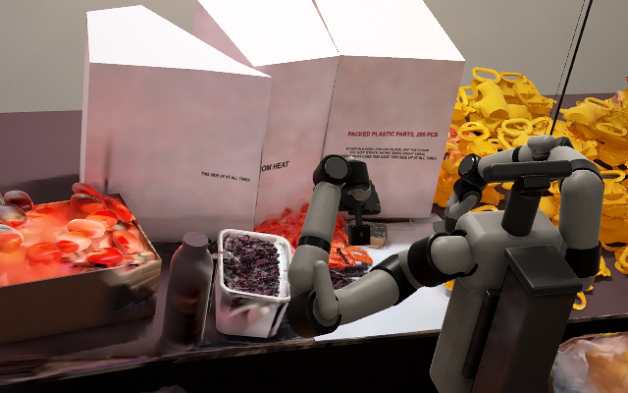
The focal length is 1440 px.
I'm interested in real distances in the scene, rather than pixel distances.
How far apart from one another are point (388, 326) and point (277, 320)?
283 mm

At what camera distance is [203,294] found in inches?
119.35

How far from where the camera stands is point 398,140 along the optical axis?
3512 mm

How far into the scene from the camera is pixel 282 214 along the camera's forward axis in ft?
11.618

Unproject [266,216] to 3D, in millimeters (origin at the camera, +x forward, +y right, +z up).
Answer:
(3518, -116, -49)

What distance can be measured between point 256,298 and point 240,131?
0.417 metres

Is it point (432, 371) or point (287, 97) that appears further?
point (287, 97)

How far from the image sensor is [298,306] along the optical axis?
2.680m

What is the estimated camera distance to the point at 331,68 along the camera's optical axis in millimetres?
3356

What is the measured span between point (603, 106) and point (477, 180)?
0.986 meters

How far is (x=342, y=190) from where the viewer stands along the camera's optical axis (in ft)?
9.322

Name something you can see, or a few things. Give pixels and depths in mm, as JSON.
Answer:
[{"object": "white plastic tub", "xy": [251, 307], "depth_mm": 3124}, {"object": "dark container", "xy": [195, 280], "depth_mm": 2998}]

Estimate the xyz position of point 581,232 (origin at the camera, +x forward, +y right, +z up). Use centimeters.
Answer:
(283.2, 52.5, -7.0)

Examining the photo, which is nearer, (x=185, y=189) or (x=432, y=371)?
(x=432, y=371)

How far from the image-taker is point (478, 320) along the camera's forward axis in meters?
2.855

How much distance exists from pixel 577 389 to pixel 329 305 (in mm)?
907

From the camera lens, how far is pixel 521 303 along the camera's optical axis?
270.5 cm

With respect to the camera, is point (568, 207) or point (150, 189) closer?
point (568, 207)
